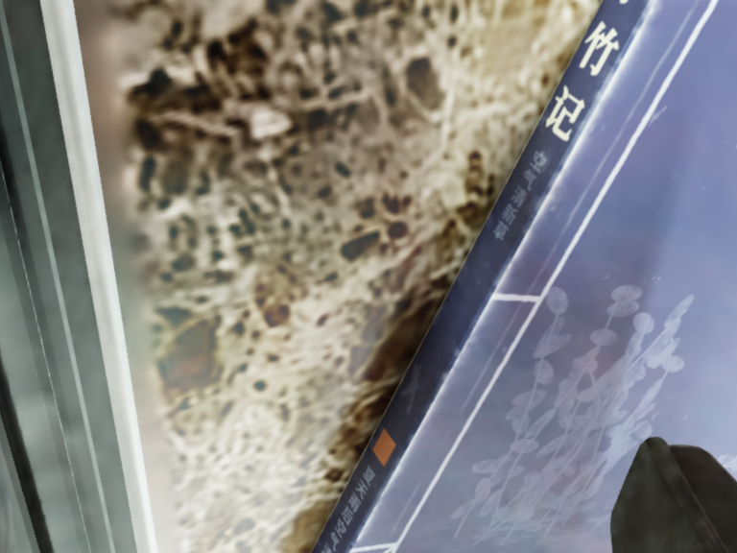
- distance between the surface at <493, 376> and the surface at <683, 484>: 5.5 centimeters
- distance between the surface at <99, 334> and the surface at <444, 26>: 6.3 centimeters
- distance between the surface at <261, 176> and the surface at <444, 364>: 4.3 centimeters
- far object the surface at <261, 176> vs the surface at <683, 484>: the surface at <261, 176>
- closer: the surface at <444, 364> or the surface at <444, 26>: the surface at <444, 26>
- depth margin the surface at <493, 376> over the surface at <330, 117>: 3.3 centimeters
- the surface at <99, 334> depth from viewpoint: 13.5 centimeters
